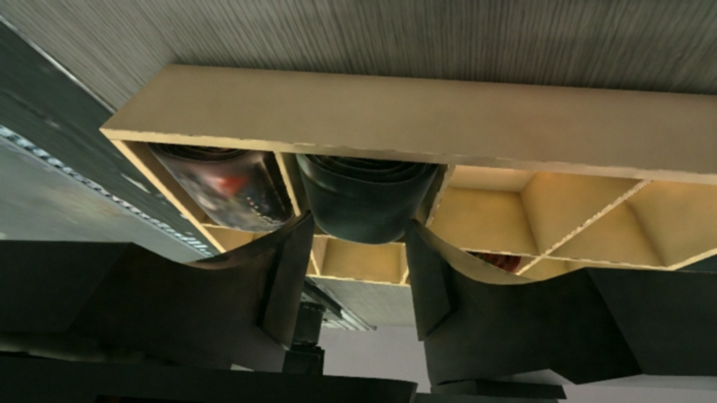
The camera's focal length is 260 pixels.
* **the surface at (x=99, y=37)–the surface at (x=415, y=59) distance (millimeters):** 166
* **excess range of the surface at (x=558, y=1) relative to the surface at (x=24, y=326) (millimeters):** 76
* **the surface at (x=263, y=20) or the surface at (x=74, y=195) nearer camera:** surface at (x=263, y=20)
